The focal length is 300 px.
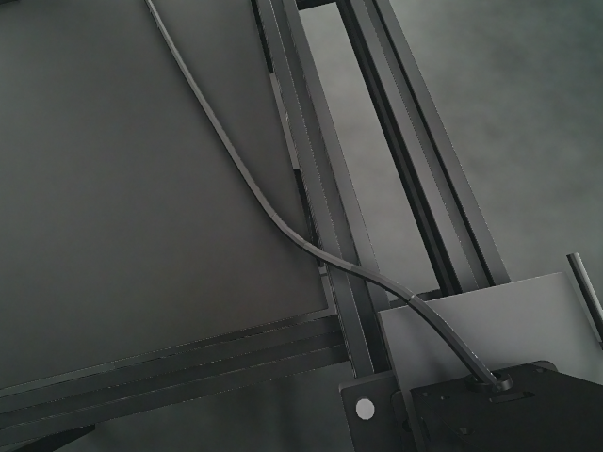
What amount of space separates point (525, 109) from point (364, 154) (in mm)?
586

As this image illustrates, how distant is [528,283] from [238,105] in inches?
9.20

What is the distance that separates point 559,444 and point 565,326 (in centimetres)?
9.5

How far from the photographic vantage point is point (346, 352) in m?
0.198

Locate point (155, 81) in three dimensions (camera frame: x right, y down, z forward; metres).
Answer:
(-0.127, -0.127, 0.263)

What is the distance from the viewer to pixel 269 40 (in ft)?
0.775

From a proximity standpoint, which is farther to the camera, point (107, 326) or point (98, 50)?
point (98, 50)

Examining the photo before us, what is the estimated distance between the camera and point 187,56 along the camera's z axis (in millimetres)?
268

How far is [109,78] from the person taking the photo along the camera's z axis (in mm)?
267

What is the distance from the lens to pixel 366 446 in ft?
0.475

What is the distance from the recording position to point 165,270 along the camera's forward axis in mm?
215

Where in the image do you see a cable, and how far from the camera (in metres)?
(312, 250), 0.185 metres

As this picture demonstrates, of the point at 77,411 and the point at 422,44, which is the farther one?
the point at 422,44

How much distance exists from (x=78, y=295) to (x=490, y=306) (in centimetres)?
26.3

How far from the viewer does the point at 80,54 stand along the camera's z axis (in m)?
0.277

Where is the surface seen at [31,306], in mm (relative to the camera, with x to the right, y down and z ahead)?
(-193, 58, 214)

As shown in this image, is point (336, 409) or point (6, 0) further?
point (336, 409)

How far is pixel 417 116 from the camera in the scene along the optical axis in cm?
21.5
